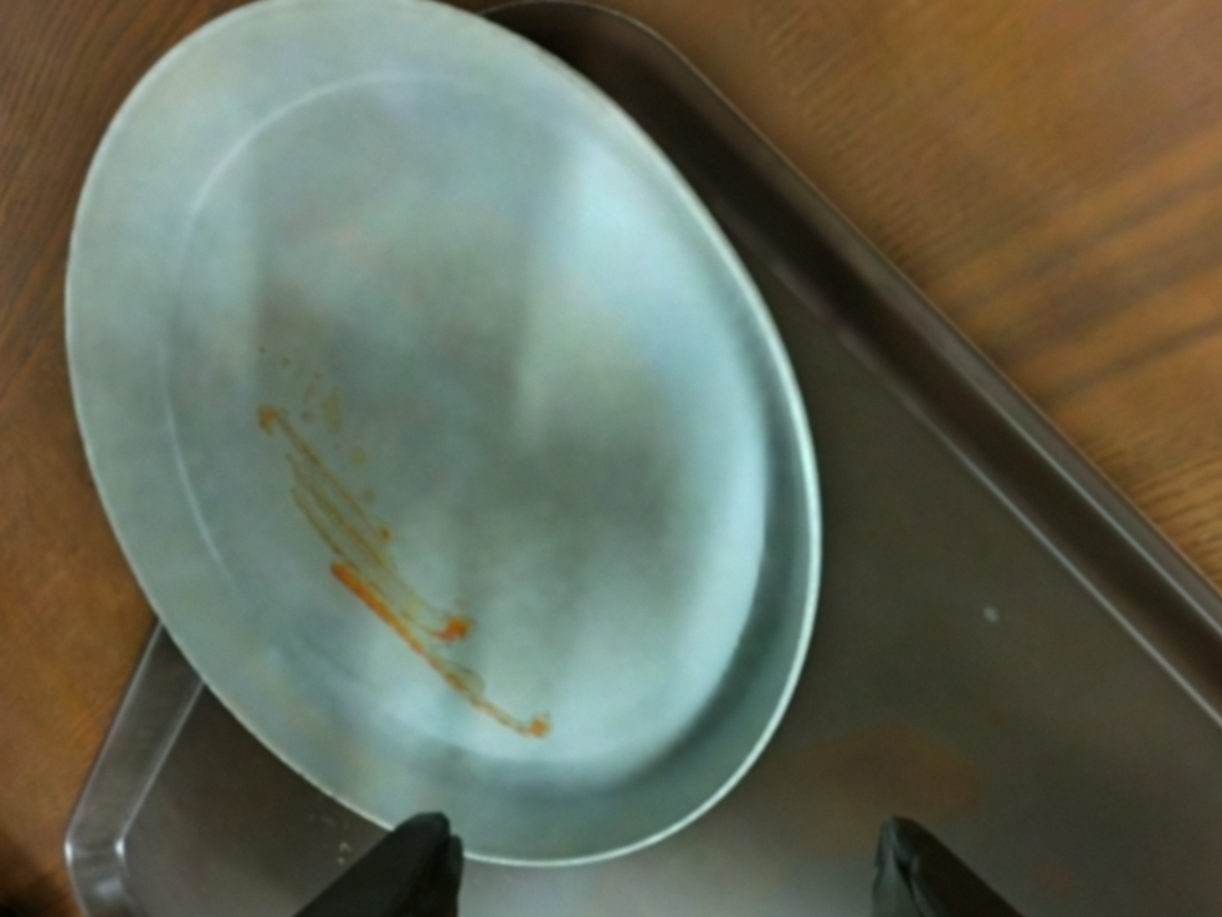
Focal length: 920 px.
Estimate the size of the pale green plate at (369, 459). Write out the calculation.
True span ~ 18.5 cm
Edge pixels: (184, 39), (700, 814)
Apparent span = sqrt((700 - 184)**2 + (814 - 39)**2) = 931 px
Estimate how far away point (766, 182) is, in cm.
15.2
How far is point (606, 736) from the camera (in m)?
0.221
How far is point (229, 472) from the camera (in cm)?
23.9
